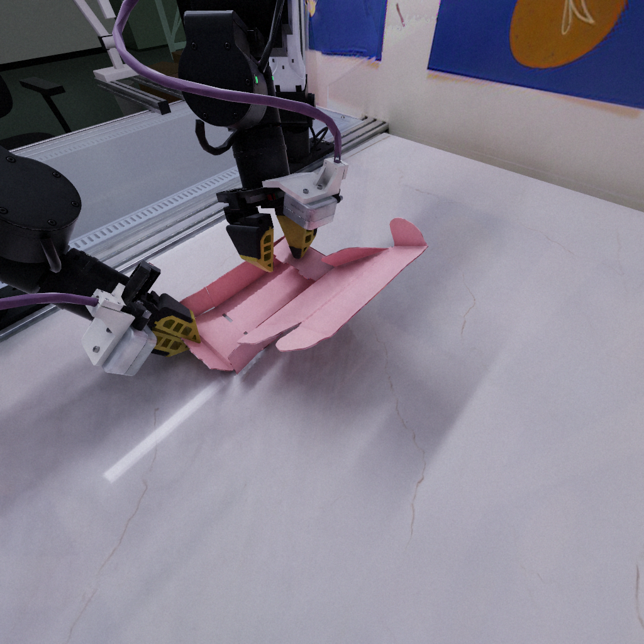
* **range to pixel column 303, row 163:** 67 cm
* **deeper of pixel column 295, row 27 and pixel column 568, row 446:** pixel column 295, row 27
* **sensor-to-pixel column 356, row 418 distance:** 33 cm
